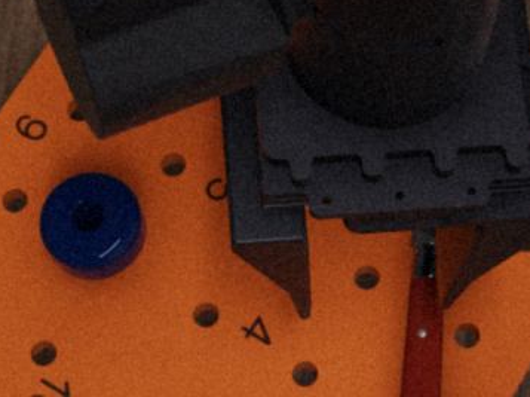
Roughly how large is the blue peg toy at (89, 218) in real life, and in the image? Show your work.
Real size: about 3.5 cm
Edges: (69, 178), (117, 274)
Size in pixels = sqrt((117 - 69)^2 + (274 - 178)^2) = 107 px
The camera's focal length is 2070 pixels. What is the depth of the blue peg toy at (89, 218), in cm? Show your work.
Distance from the camera = focal length * real size / size in pixels = 2070 * 3.5 / 107 = 67.7 cm
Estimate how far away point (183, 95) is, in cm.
48.3
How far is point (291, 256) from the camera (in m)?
0.59
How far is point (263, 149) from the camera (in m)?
0.57
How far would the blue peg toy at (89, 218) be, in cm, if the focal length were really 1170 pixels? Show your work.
Distance from the camera = focal length * real size / size in pixels = 1170 * 3.5 / 107 = 38.3 cm
